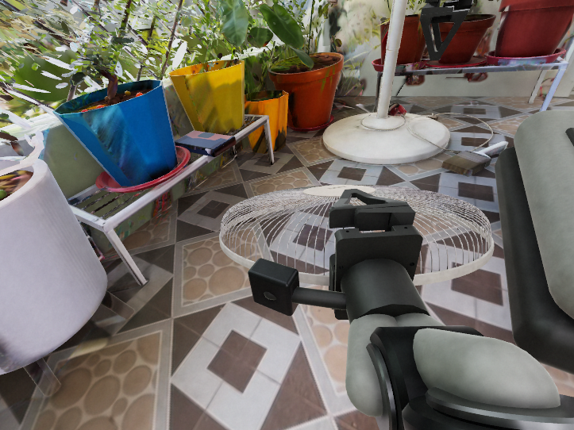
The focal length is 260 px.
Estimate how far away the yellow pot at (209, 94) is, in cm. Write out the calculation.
True span: about 17.3 cm
Edges: (181, 103), (244, 94)
Span in the image = sqrt((244 - 181)^2 + (103 - 94)^2) = 64 px
Distance = focal length * true span / span in the image = 260 * 17.3 / 64 = 70.3 cm
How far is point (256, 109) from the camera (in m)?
0.875
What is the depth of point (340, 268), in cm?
22.6
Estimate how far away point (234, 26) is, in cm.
69.2
